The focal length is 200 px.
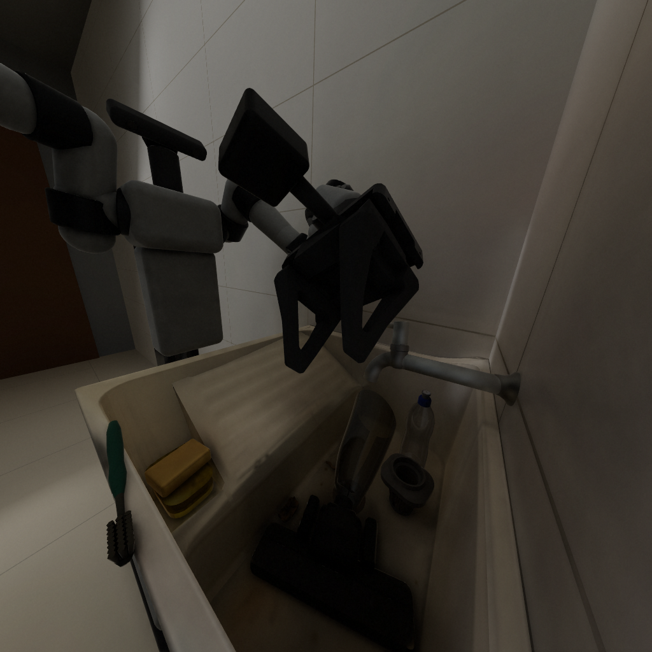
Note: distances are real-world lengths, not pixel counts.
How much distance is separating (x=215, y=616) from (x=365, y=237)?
24.0 cm

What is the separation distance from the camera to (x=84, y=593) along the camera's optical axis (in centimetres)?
66.7

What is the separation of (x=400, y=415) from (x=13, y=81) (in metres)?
0.944

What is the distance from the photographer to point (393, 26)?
0.442m

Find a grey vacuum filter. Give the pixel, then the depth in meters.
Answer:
[395, 471], 0.405 meters

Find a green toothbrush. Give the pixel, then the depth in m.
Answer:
(121,546), 0.139 m

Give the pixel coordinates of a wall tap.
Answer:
(499,385)

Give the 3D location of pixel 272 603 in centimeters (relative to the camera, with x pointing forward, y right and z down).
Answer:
(28.9, -7.7, 39.7)

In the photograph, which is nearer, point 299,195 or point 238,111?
point 238,111

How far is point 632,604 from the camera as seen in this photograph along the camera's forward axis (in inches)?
2.51

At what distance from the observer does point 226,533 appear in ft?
0.999

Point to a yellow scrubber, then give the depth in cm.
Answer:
(202, 484), 29.6 cm

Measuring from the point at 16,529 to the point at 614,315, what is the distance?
1763 mm

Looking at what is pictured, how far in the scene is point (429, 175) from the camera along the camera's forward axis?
45.9cm

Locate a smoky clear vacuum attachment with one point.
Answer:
[373,427]

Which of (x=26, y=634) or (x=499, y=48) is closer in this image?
(x=499, y=48)

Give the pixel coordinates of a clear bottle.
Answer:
(421, 421)

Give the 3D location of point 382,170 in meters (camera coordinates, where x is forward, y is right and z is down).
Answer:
(0.512, 0.143, -0.392)

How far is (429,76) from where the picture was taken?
1.392 feet

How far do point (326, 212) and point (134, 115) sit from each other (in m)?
0.580

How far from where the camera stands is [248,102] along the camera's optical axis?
101 mm

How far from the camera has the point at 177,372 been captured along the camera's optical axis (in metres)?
0.402

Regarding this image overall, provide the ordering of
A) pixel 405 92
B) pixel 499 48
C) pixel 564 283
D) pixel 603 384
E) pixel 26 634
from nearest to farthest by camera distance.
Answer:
pixel 603 384, pixel 564 283, pixel 499 48, pixel 405 92, pixel 26 634
